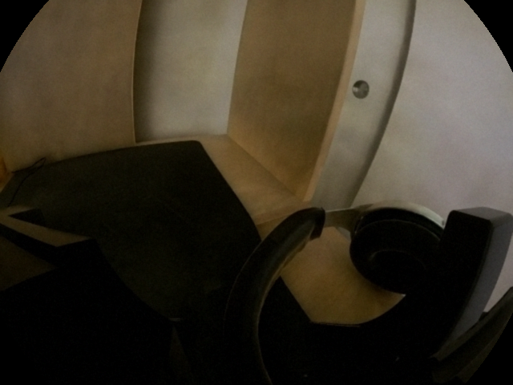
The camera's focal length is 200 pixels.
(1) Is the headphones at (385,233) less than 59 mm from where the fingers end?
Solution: Nope
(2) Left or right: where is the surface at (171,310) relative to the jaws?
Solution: Left
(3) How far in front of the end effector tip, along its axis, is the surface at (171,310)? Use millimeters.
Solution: 15 mm
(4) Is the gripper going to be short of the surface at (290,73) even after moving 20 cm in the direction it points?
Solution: Nope
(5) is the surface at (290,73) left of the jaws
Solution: Nope
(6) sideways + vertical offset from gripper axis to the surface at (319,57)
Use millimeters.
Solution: 74 mm right, 224 mm up
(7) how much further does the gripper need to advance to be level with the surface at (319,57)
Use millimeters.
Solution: 99 mm
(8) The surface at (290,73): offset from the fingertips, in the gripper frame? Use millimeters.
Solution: 49 mm right, 222 mm up, 142 mm forward
